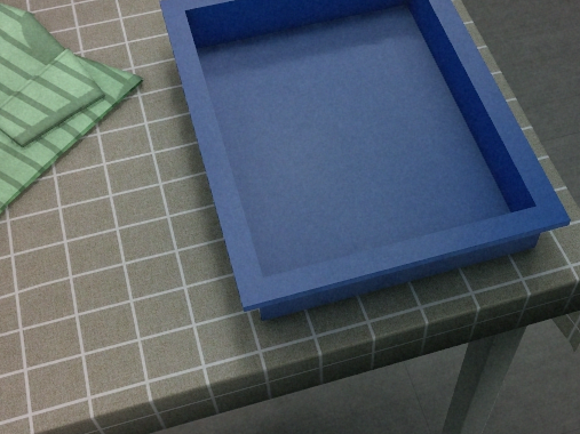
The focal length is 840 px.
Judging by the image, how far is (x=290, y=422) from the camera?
1448 mm

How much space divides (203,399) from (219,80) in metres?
0.34

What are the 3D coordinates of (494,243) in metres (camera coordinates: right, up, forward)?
(0.172, -0.022, 0.694)

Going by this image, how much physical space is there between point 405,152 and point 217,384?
29.0cm

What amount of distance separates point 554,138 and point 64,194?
1.24m

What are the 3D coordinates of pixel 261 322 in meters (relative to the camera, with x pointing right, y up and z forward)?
(-0.025, -0.091, 0.726)

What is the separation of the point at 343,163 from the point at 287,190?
6.2 centimetres

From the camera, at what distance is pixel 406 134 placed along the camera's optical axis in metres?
0.83

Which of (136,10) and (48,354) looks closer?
(48,354)

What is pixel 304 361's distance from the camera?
710mm

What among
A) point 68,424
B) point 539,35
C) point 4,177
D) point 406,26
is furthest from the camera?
point 539,35

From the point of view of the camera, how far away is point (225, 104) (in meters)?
0.86

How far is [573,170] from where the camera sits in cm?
171.6

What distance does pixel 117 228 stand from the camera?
0.79 meters

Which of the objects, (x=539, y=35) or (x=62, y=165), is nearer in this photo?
(x=62, y=165)

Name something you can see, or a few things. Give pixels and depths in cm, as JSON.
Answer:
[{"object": "tub", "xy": [303, 135], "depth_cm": 83.2}]

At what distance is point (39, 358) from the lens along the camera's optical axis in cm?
71.8

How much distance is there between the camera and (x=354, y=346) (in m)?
0.71
